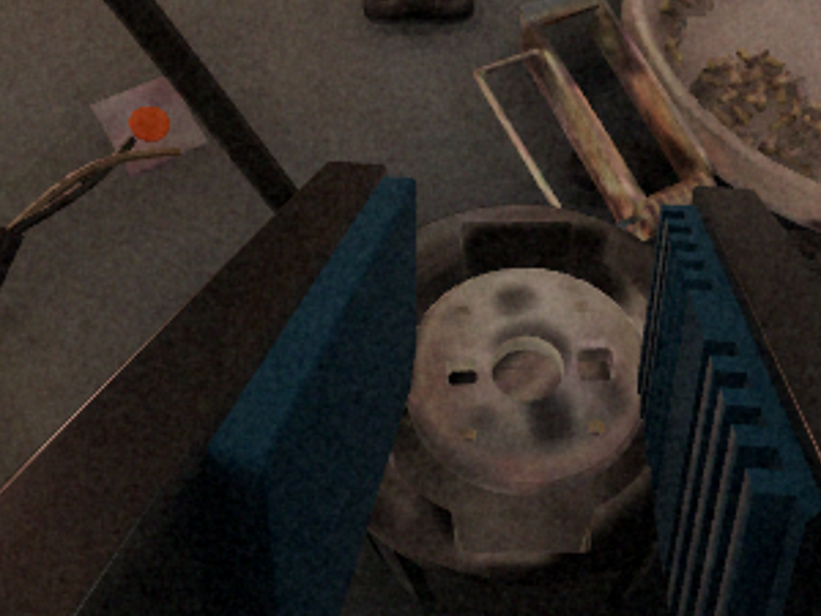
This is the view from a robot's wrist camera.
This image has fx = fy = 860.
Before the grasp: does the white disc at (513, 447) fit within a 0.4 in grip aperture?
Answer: No.
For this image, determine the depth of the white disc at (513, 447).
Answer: Approx. 3.3 in.
